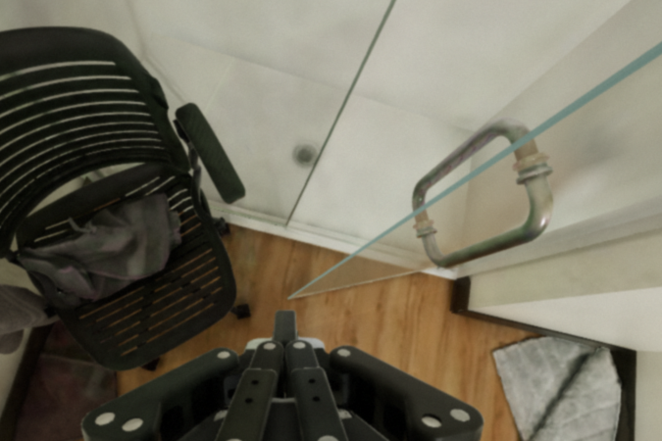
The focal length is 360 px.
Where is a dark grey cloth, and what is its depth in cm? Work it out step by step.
Pixel: (93, 262)
Edge pixels: (89, 220), (122, 287)
Apparent size = √((122 - 89)² + (287 - 220)²) = 75 px
Physical size ≈ 19.1 cm
Depth = focal length × physical size / apparent size = 360 × 19.1 / 75 = 91.7 cm
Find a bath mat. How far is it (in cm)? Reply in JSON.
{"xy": [561, 435], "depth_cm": 146.6}
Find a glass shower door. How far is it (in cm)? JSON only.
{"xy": [568, 169], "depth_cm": 38.4}
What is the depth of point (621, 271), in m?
0.881
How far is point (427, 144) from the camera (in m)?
1.659
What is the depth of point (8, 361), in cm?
109.2
